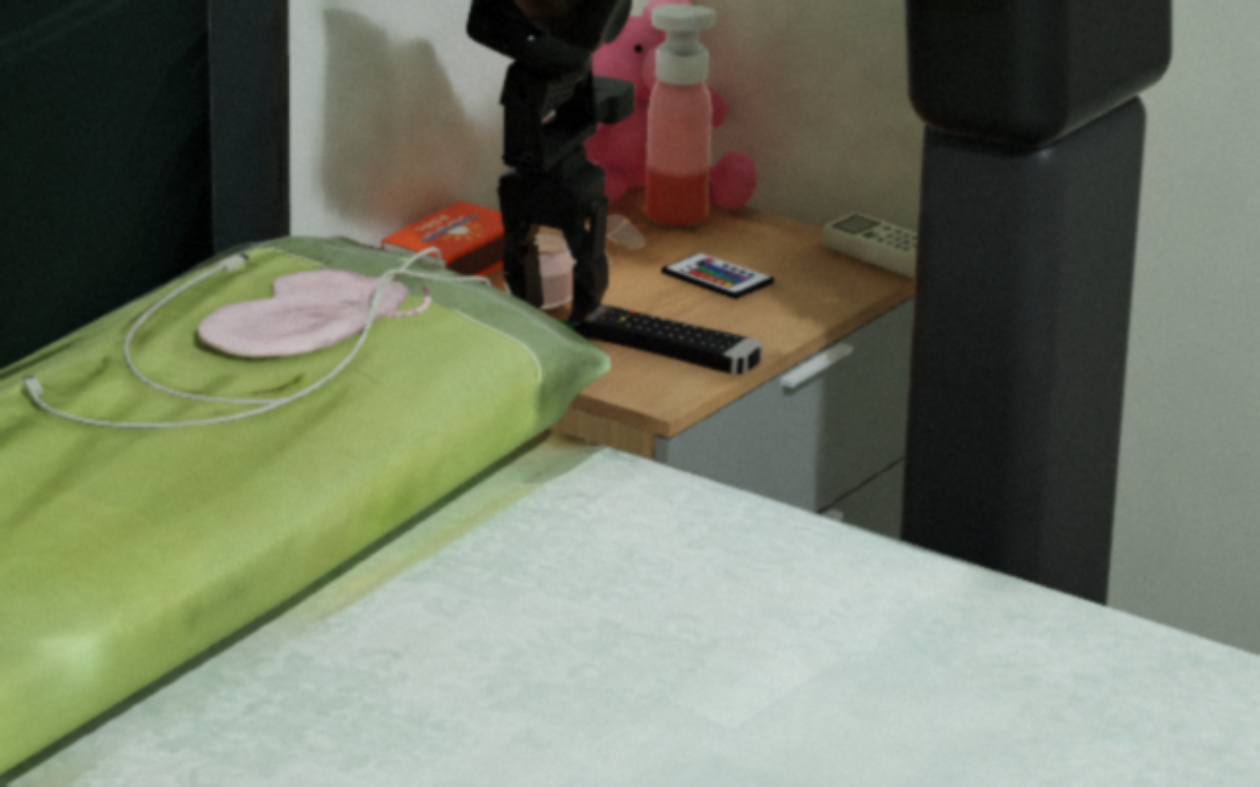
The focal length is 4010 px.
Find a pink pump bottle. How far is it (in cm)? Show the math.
Position in the image: (680, 117)
Edge pixels: (678, 85), (678, 226)
Span in pixels = 226 - 85 = 141 px
Real span ~ 14.4 cm
Distance from the camera = focal length * real span / span in pixels = 4010 * 14.4 / 141 = 409.5 cm
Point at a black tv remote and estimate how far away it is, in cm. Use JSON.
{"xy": [611, 325], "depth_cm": 369.2}
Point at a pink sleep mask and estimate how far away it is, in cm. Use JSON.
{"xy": [280, 327], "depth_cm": 317.9}
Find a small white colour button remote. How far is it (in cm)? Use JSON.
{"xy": [719, 274], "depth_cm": 383.2}
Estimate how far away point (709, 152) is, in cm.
395.2
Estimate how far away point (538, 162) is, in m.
3.556
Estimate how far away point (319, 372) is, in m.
3.138
